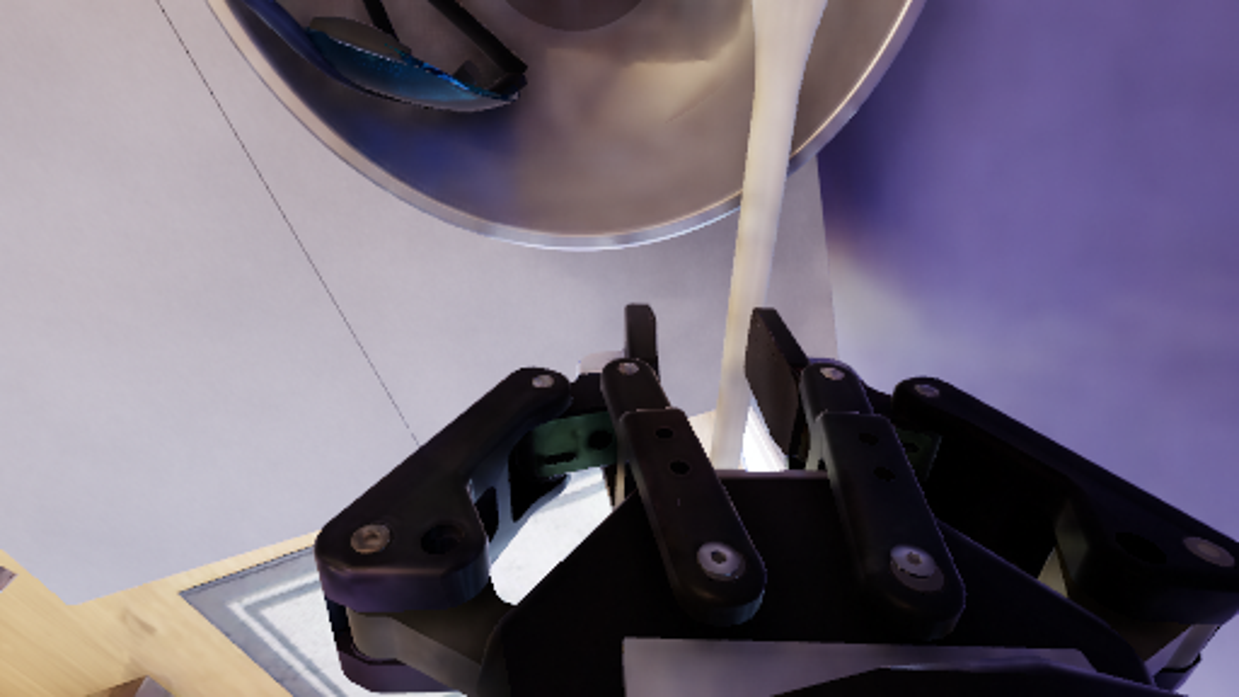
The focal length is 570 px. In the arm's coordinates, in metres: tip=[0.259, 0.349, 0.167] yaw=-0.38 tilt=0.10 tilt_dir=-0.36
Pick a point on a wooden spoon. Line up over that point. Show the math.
Wooden spoon: pixel (775, 20)
Spot straight below the gripper: (646, 236)
Error right in the picture ≈ 0.016 m
Error up in the picture ≈ 0.082 m
Picture right, in the arm's axes = (cos(yaw), sin(yaw)) = (cos(-0.38), sin(-0.38)) = (0.929, -0.371)
Picture up, in the arm's axes = (-sin(yaw), cos(yaw)) = (0.371, 0.929)
Move = error right × picture right + error up × picture up = 0.016 × (0.929, -0.371) + 0.082 × (0.371, 0.929) = (0.045, 0.070) m
New position = tip + move = (0.259, 0.349) + (0.045, 0.070) = (0.304, 0.419) m
Distance to move = √(0.045² + 0.070²) = 0.083 m
Already lined up (within 0.02 m)? 0.083 ≥ 0.02, so no
